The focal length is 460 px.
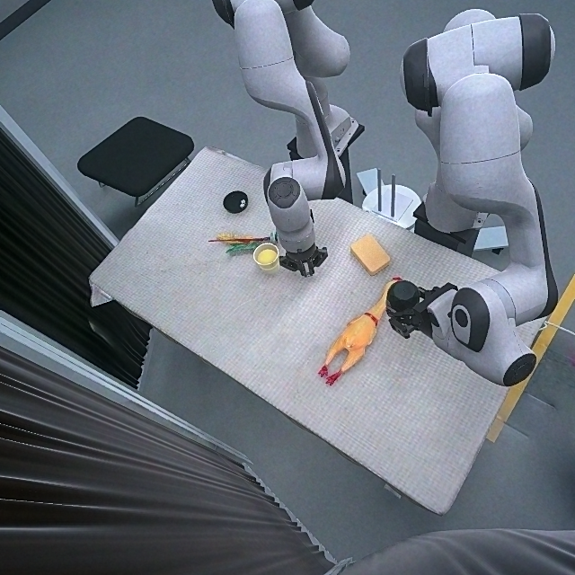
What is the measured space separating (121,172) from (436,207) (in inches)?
55.23

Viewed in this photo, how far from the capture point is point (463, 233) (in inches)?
49.47

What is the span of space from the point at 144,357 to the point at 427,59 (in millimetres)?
1602

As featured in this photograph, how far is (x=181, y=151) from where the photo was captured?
6.585 ft

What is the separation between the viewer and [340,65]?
3.865ft

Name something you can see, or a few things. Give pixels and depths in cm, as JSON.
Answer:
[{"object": "dice dish", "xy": [238, 196], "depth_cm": 148.5}, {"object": "chair", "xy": [117, 161], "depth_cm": 205.2}, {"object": "tan rectangular block", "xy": [358, 249], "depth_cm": 127.7}, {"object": "white paper cup", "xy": [273, 246], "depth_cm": 128.5}, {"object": "feather shuttlecock", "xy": [246, 246], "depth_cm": 136.1}, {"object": "orange rubber chicken", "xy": [355, 333], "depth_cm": 112.8}]

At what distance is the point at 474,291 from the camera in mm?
749

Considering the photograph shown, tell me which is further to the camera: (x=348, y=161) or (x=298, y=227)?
(x=348, y=161)

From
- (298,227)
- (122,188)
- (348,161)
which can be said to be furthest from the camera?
(122,188)

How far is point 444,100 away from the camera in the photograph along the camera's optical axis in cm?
65.9

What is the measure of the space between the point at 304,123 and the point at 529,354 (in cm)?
94.4

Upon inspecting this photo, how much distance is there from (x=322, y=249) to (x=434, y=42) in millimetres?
570

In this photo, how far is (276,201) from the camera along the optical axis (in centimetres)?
95.0

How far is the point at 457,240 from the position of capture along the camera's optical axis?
1.270 meters

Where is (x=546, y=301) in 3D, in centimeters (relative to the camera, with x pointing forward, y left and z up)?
(76.0, -43.2, -2.3)

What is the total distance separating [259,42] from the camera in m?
0.854

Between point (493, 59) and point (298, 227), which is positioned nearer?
point (493, 59)

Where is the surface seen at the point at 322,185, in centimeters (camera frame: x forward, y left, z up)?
(101.1, -7.7, 22.6)
